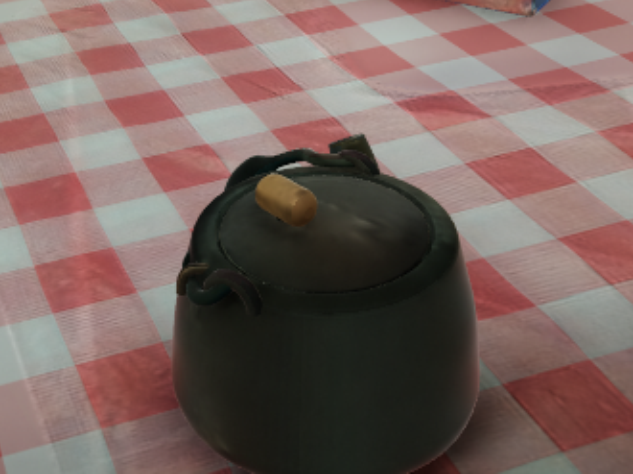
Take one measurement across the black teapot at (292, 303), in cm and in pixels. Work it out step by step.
Actual span ≈ 8.3 cm
Endpoints: (176, 303), (473, 303)
Apparent span = 473 − 176 = 297 px
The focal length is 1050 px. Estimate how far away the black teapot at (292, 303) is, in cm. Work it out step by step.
Distance from the camera = focal length × actual span / apparent span = 1050 × 8.3 / 297 = 29.3 cm
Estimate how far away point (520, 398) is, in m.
0.318
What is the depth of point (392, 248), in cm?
28.6
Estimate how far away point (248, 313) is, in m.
0.276
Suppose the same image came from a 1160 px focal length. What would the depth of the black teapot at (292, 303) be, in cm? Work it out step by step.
Distance from the camera = focal length × actual span / apparent span = 1160 × 8.3 / 297 = 32.4 cm
